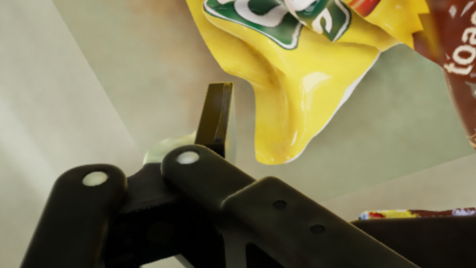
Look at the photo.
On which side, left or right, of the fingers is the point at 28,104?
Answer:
left
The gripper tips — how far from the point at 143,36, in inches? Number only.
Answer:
3.3
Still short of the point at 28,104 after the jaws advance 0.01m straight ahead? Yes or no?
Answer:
yes
